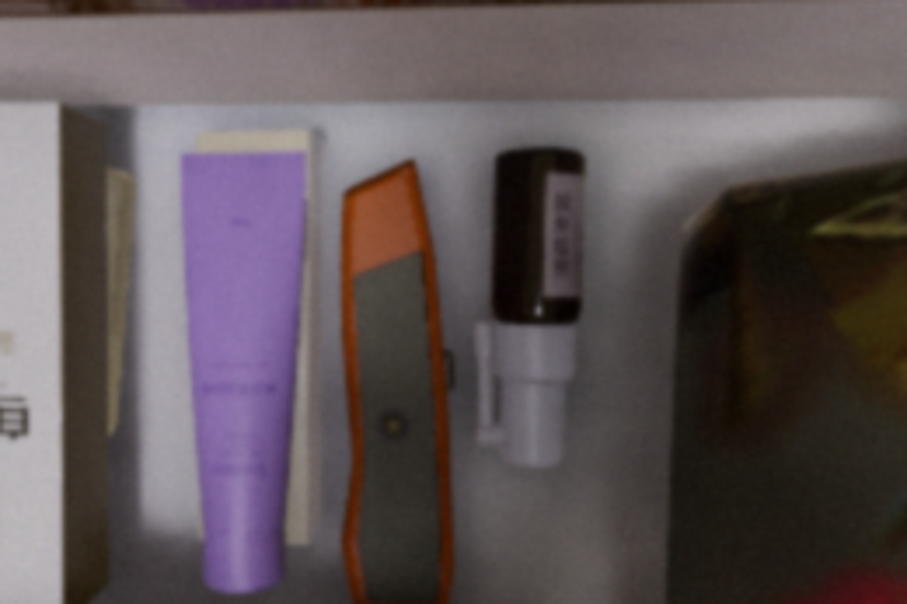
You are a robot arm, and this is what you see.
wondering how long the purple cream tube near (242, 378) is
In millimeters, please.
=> 120 mm
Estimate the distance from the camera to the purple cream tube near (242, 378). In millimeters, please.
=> 212 mm
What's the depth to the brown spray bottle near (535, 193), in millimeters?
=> 216 mm
